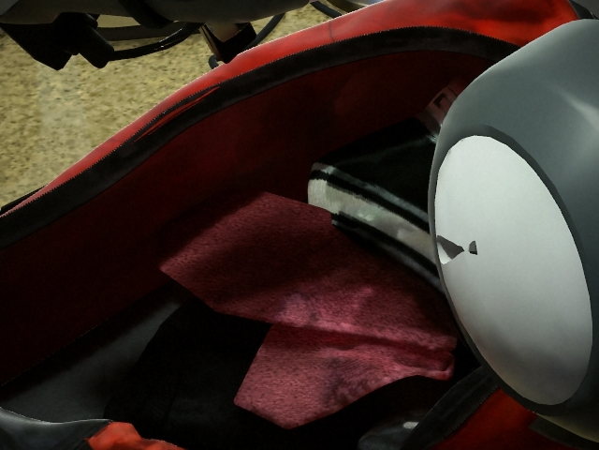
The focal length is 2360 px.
From the camera, how far is pixel column 4, row 96 in centimeters? Reply in plain English.

Along the camera's viewing axis, pixel column 4, row 96 is 171 cm out.

What's the depth of the pink cloth @ column 352, row 317 in this frame in centimeters? Reply in plain English.

Along the camera's viewing axis, the pink cloth @ column 352, row 317 is 138 cm out.

Which has the lower depth value, pixel column 531, row 358 or pixel column 38, row 285? Reply in plain English.

Looking at pixel column 531, row 358 and pixel column 38, row 285, the camera sits closer to pixel column 531, row 358.

